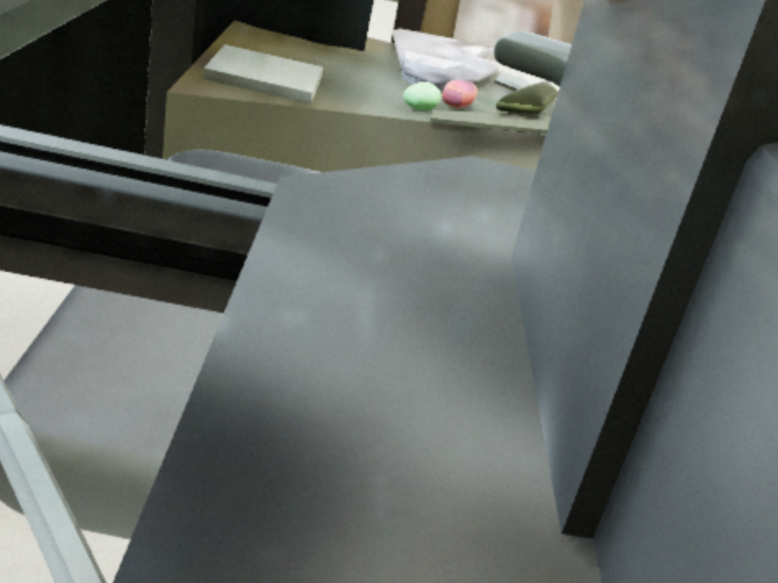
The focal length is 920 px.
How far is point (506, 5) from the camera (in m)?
1.393
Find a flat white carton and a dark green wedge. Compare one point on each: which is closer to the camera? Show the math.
Flat white carton: pixel (280, 84), depth ≈ 93.6 cm
Dark green wedge: pixel (524, 94), depth ≈ 107.5 cm
Compare the depths: 93.6 < 107.5
Closer to the camera: flat white carton
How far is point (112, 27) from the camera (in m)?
1.178
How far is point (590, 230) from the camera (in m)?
0.103
